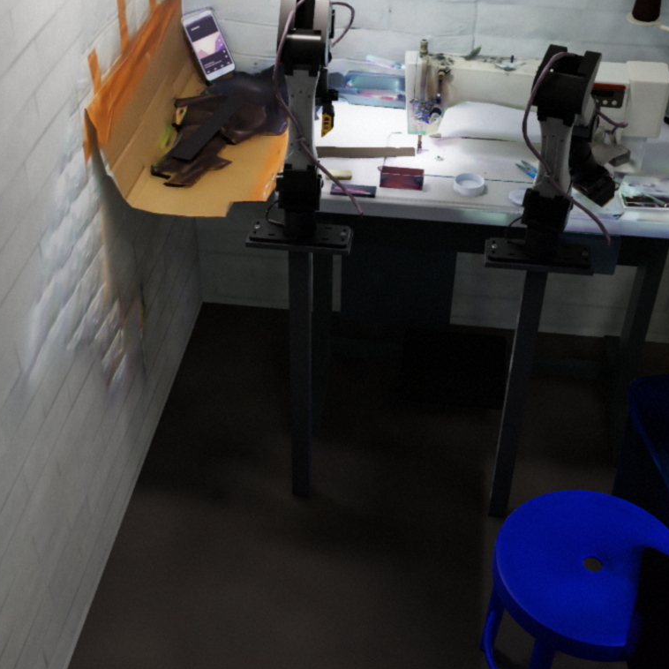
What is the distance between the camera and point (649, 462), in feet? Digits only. 7.5
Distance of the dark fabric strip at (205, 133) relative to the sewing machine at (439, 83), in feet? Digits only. 1.8
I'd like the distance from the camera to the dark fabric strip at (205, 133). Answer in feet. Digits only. 7.8
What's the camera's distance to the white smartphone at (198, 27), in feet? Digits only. 8.5
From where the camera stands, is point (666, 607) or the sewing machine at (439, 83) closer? point (666, 607)
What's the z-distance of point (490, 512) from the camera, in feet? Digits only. 8.3
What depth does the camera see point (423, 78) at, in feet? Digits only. 7.2
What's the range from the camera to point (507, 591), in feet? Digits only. 6.1
